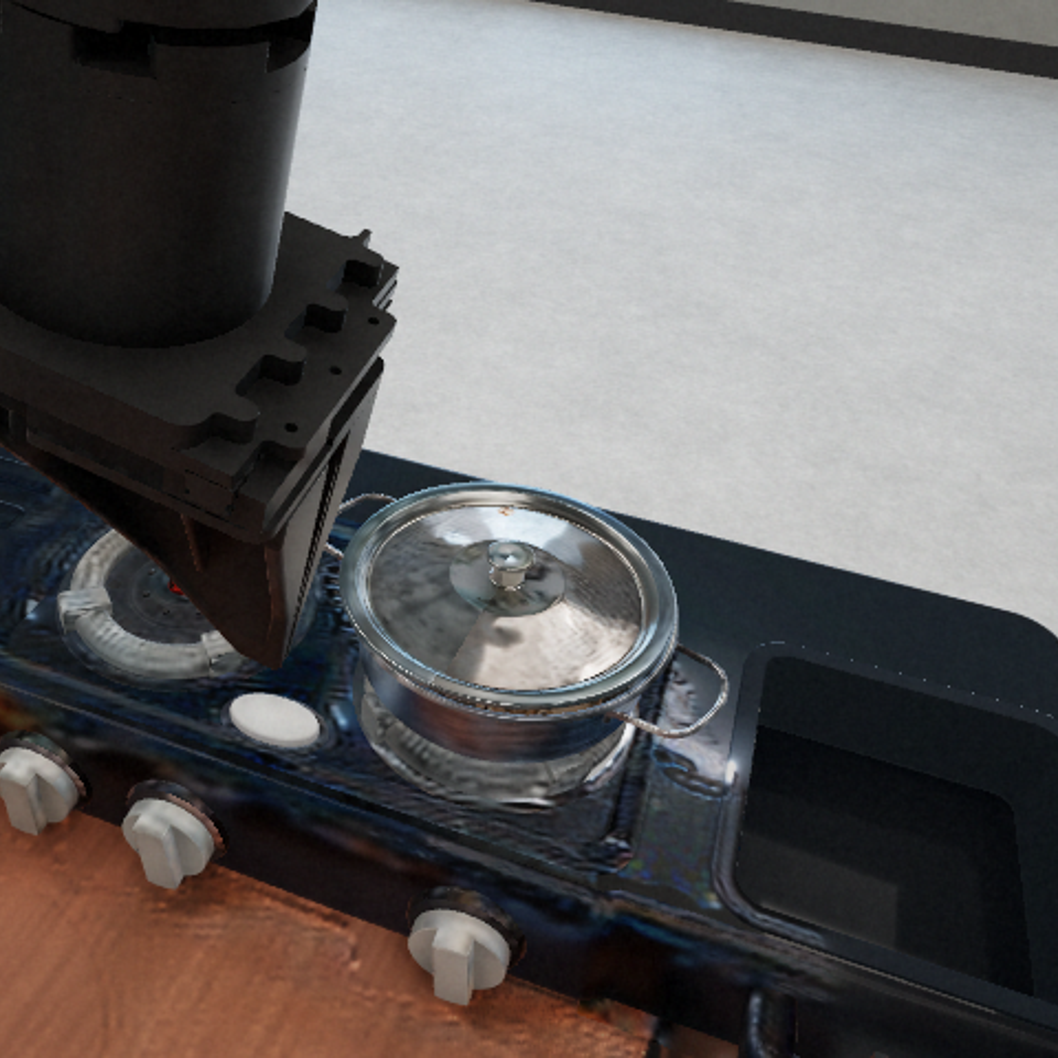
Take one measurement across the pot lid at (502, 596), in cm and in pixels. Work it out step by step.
Actual span ≈ 9.8 cm
Edges: (339, 596), (674, 596)
Span in pixels = 674 - 339 = 335 px
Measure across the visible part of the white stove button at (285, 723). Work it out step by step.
Actual span ≈ 2.9 cm
Edges: (231, 706), (319, 735)
Span in pixels = √((319 - 231)² + (735 - 706)²) = 93 px
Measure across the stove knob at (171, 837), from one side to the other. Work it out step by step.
Actual span ≈ 2.1 cm
Edges: (139, 854), (200, 822)
Span in pixels = √((200 - 139)² + (854 - 822)²) = 69 px
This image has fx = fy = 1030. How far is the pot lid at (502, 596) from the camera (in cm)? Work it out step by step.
Distance = focal length · actual span / span in pixels = 1030 · 9.8 / 335 = 30.1 cm
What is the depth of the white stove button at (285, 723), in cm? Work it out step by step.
Distance = focal length · actual span / span in pixels = 1030 · 2.9 / 93 = 32.1 cm
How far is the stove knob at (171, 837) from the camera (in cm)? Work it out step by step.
Distance = focal length · actual span / span in pixels = 1030 · 2.1 / 69 = 31.3 cm
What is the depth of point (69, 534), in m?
0.378
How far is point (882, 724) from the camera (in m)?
0.347
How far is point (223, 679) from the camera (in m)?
0.329
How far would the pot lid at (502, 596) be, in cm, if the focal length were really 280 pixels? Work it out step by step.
Distance = focal length · actual span / span in pixels = 280 · 9.8 / 335 = 8.2 cm
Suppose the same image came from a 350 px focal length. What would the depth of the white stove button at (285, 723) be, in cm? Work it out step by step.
Distance = focal length · actual span / span in pixels = 350 · 2.9 / 93 = 10.9 cm
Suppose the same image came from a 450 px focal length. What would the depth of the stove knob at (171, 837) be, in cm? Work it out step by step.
Distance = focal length · actual span / span in pixels = 450 · 2.1 / 69 = 13.7 cm
